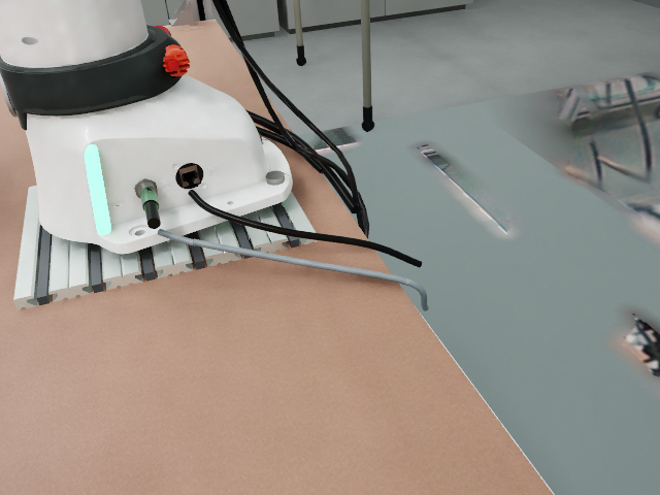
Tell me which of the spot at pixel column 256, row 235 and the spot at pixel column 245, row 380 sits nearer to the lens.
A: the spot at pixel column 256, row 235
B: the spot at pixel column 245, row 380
B
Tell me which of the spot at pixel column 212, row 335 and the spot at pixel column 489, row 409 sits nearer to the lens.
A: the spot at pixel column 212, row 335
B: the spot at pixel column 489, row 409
B
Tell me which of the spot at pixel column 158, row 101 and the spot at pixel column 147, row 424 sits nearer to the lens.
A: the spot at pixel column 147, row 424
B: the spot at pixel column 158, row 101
A
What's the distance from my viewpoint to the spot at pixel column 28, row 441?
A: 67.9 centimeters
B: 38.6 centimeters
B
